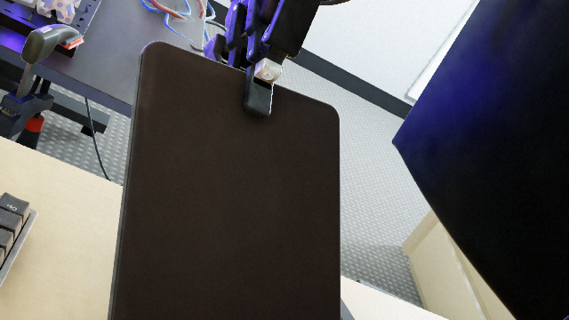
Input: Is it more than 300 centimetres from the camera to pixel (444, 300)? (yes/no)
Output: no
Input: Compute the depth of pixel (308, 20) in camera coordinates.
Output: 49.5 centimetres or so.
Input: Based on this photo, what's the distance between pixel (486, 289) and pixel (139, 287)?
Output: Best guess: 184.1 centimetres.
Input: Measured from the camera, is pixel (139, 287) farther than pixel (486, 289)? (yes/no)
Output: no
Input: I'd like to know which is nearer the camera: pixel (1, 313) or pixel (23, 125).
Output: Pixel (1, 313), by the look of it.
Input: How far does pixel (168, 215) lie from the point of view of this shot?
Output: It's about 42.7 centimetres away.
